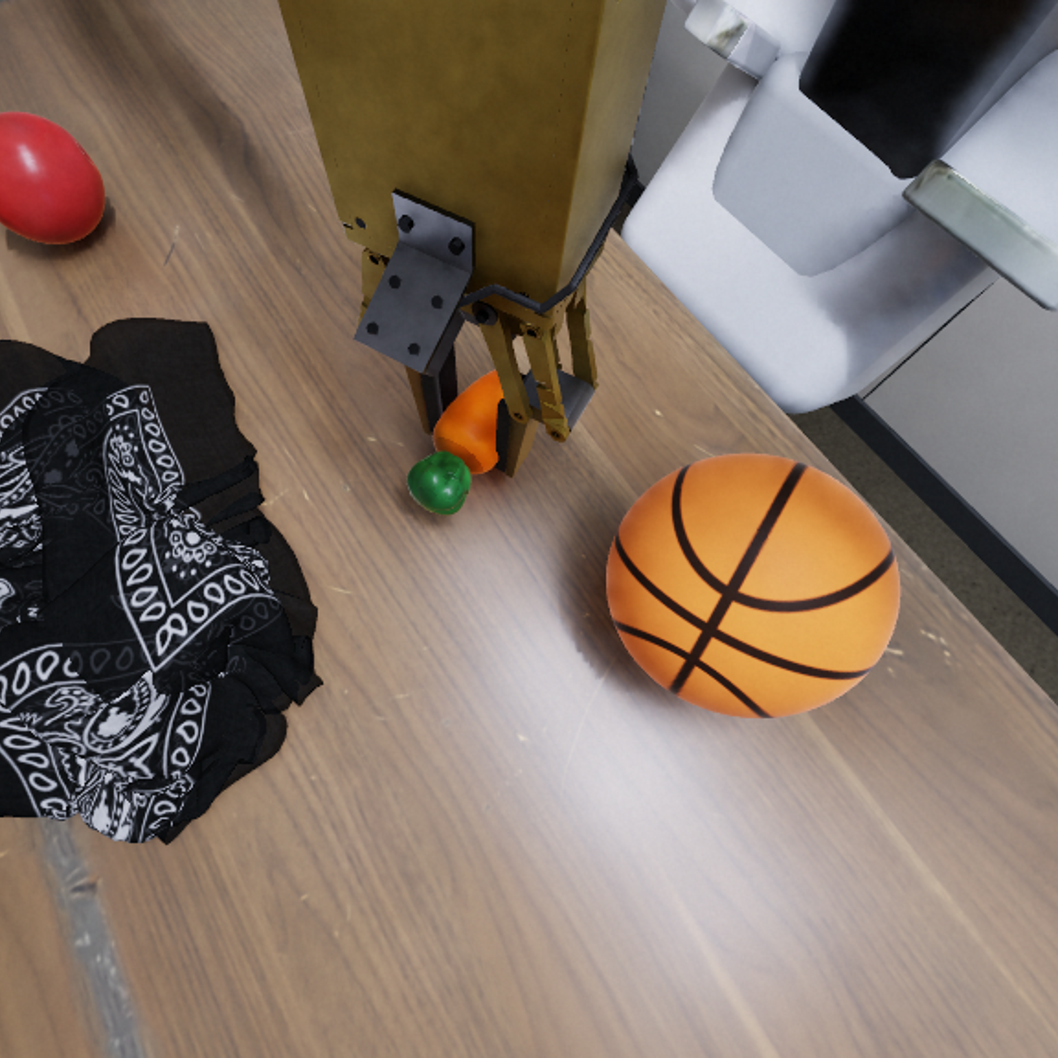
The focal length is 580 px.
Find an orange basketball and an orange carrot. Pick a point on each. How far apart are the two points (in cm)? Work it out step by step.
Orange basketball: at (807, 568), depth ~ 20.6 cm
Orange carrot: at (445, 471), depth ~ 29.9 cm
Difference across the image ~ 13.8 cm
Depth difference = 29.9 - 20.6 = 9.3 cm
Straight-line distance = sqrt(difference across the image**2 + depth difference**2) = sqrt(13.8**2 + 9.3**2) = 16.6 cm
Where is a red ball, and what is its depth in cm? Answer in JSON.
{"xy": [37, 160], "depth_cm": 36.8}
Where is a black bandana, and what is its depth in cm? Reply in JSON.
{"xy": [147, 687], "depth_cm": 25.8}
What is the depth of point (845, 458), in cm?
127.8
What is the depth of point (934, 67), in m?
0.42
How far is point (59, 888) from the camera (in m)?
0.29
